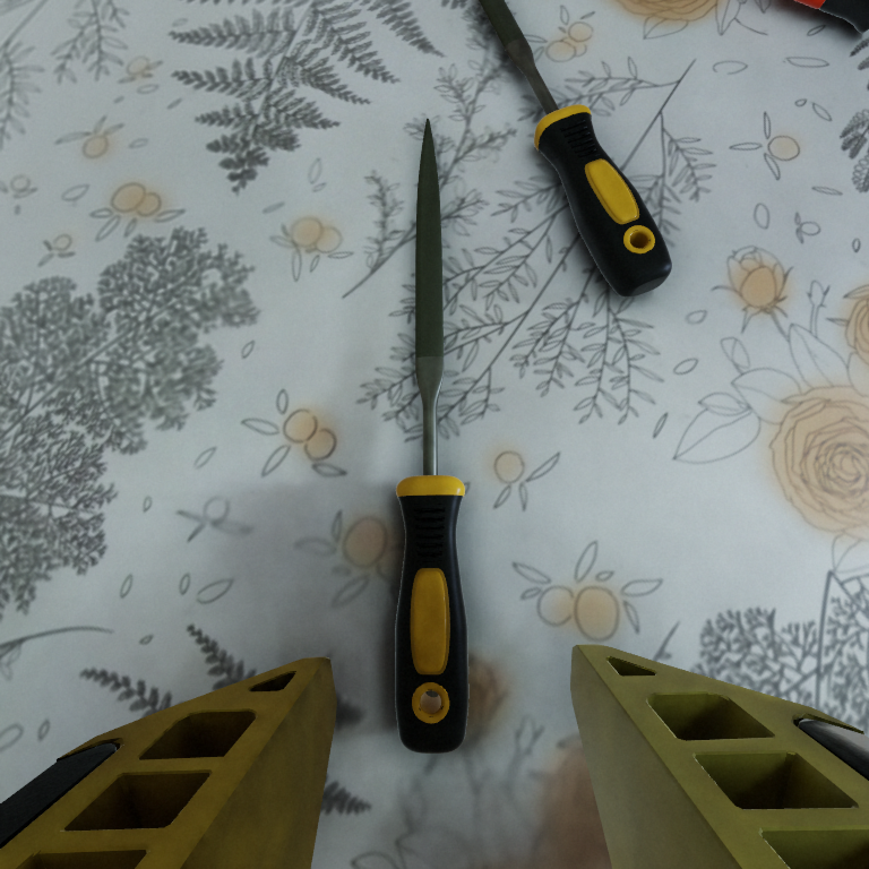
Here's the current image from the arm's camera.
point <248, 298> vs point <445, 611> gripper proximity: point <445, 611>
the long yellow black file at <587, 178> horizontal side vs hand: right
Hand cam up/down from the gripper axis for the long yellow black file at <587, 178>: up
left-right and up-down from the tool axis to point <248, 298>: left by 6.0 cm, up by 6.6 cm
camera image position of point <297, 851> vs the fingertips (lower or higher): lower
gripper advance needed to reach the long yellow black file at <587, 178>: 7.5 cm
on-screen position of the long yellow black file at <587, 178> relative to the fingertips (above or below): above
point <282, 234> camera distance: 14.4 cm
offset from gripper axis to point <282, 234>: left by 5.1 cm, up by 8.4 cm
